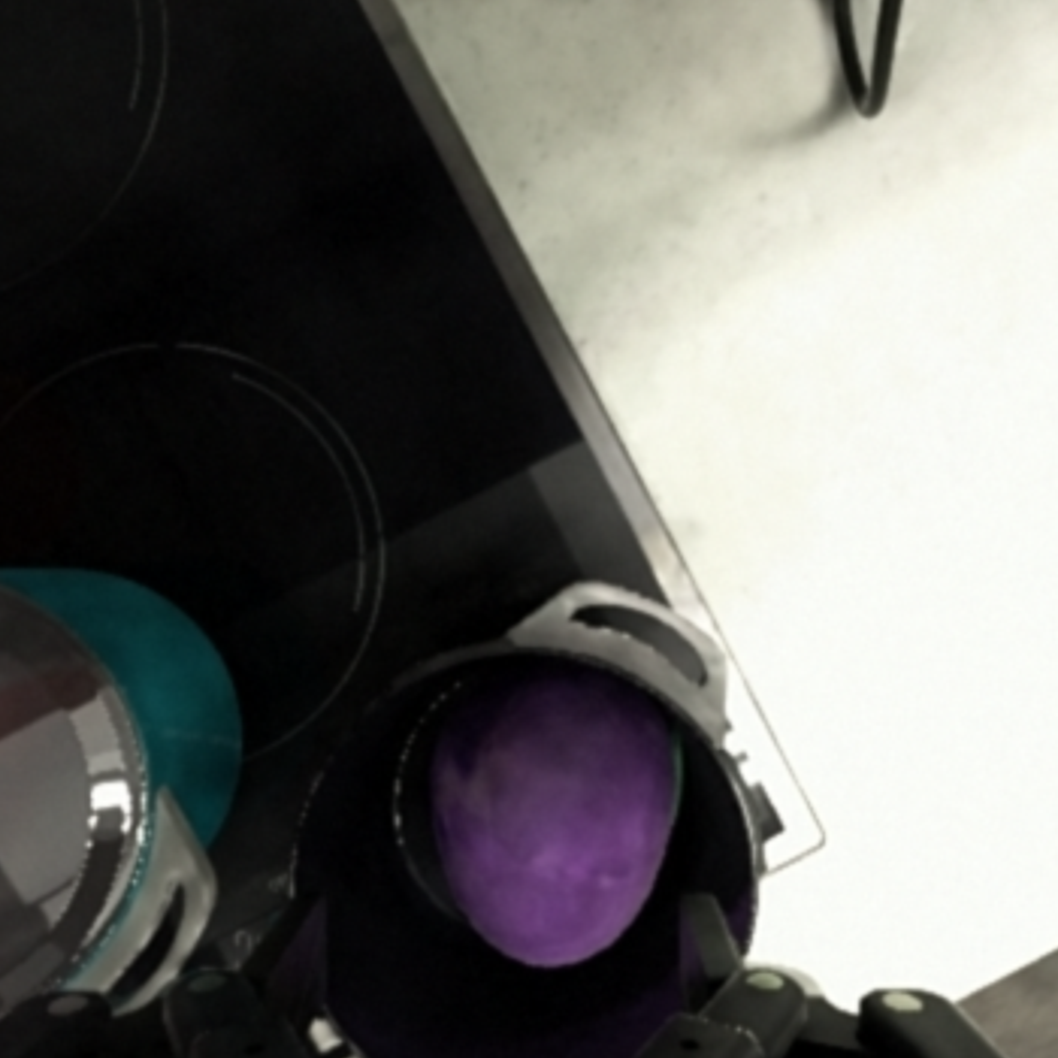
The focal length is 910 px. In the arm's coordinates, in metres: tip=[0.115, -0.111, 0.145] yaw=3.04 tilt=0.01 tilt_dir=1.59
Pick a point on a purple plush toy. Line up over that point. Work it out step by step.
Purple plush toy: pixel (521, 778)
Where the gripper would land: (517, 850)
Offset right in the image ≈ 0.001 m
Offset up in the image ≈ 0.018 m
Image right, in the arm's axes = (cos(yaw), sin(yaw)) = (cos(3.04), sin(3.04)) = (-0.995, 0.101)
Image up, in the arm's axes = (-sin(yaw), cos(yaw)) = (-0.101, -0.995)
Move = offset right × image right + offset up × image up = 0.001 × (-0.995, 0.101) + 0.018 × (-0.101, -0.995) = (-0.003, -0.018) m
Target = tip + move = (0.115, -0.111) + (-0.003, -0.018) = (0.112, -0.129) m
Distance to move = √((-0.003)² + (-0.018)²) = 0.018 m
Lined up to begin with (within 0.02 m)? 0.018 < 0.02, so yes
